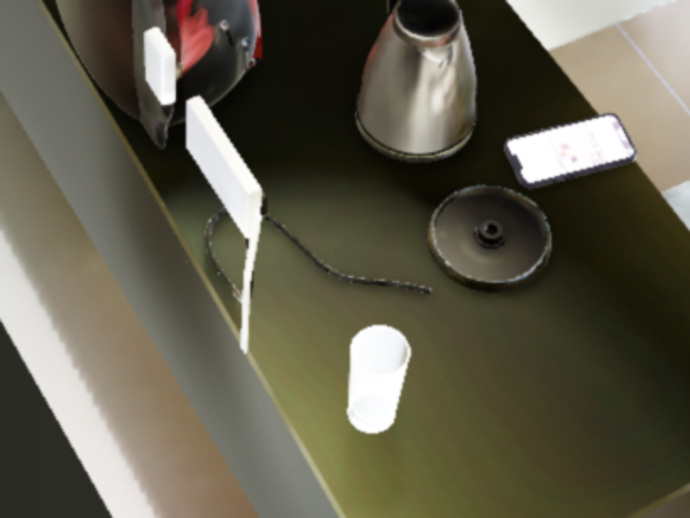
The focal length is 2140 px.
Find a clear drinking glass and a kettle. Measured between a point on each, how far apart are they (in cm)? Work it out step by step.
Clear drinking glass: pixel (366, 398), depth: about 244.2 cm
Kettle: pixel (415, 122), depth: about 265.8 cm
Offset in the image plane: about 34.3 cm
Depth offset = 265.8 - 244.2 = 21.6 cm
Straight-line distance = sqrt(offset in the image plane^2 + depth offset^2) = sqrt(34.3^2 + 21.6^2) = 40.5 cm
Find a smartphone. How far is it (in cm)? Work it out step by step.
Location: (607, 144)
Opposite edges: (512, 165), (629, 135)
Size in the image = sqrt((629 - 512)^2 + (165 - 135)^2) = 121 px
Actual size: about 16.1 cm
Depth = focal length * actual size / size in the image = 2140 * 16.1 / 121 = 284.7 cm
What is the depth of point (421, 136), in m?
2.677
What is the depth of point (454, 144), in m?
2.712
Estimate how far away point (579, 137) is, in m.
2.742
